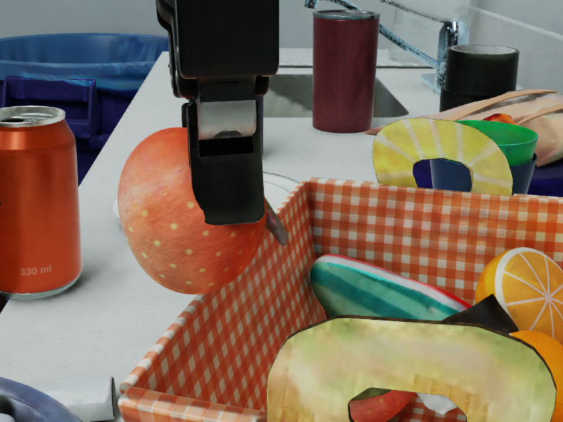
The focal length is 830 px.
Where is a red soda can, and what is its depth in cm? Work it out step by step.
Pixel: (14, 201)
Endpoints: (22, 106), (33, 298)
Span in pixels = √((33 - 22)² + (298 - 106)²) = 192 px
Real span ≈ 13.2 cm
Distance from the camera = focal length · real span / span in pixels = 830 · 13.2 / 192 = 57.1 cm
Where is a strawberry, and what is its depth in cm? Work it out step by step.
Pixel: (175, 218)
Endpoints: (141, 141), (235, 278)
Span in pixels = √((235 - 141)² + (278 - 141)²) = 166 px
Real span ≈ 5.3 cm
Distance from the camera = focal length · real span / span in pixels = 830 · 5.3 / 166 = 26.5 cm
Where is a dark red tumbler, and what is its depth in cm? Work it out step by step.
Pixel: (344, 107)
Endpoints: (346, 10), (346, 133)
Span in pixels = 133 - 10 = 123 px
Real span ≈ 15.7 cm
Distance from the camera = focal length · real span / span in pixels = 830 · 15.7 / 123 = 105.9 cm
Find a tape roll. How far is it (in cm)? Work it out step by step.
Pixel: (501, 77)
Endpoints: (445, 67), (517, 72)
Span in pixels = √((517 - 445)² + (72 - 67)²) = 72 px
Real span ≈ 8.9 cm
Distance from the camera = focal length · real span / span in pixels = 830 · 8.9 / 72 = 102.6 cm
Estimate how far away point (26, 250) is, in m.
0.545
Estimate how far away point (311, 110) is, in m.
1.487
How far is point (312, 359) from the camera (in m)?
0.245
